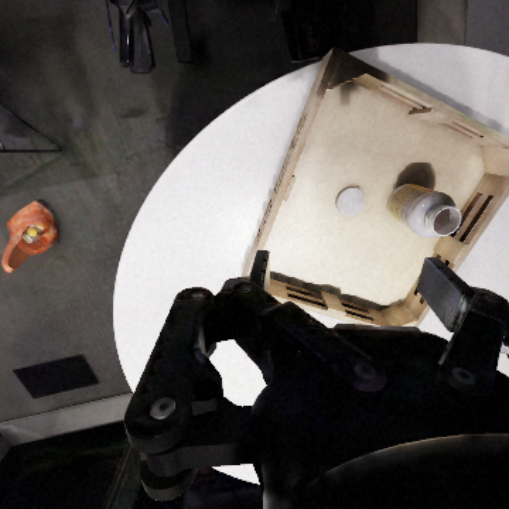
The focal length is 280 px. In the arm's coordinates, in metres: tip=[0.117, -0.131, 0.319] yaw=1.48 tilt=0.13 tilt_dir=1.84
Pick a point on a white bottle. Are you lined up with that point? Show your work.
White bottle: pixel (414, 207)
Going straight down, the gripper lands at: (291, 190)
Error right in the image ≈ 0.139 m
Error up in the image ≈ -0.004 m
Image right, in the arm's axes = (cos(yaw), sin(yaw)) = (cos(1.48), sin(1.48)) = (0.091, 0.996)
Image up, in the arm's axes = (-sin(yaw), cos(yaw)) = (-0.996, 0.091)
Move = error right × image right + error up × image up = 0.139 × (0.091, 0.996) + (-0.004) × (-0.996, 0.091) = (0.017, 0.138) m
Target = tip + move = (0.117, -0.131) + (0.017, 0.138) = (0.134, 0.007) m
Length of the move = √(0.017² + 0.138²) = 0.139 m
Lined up (within 0.02 m)? 0.139 ≥ 0.02, so no
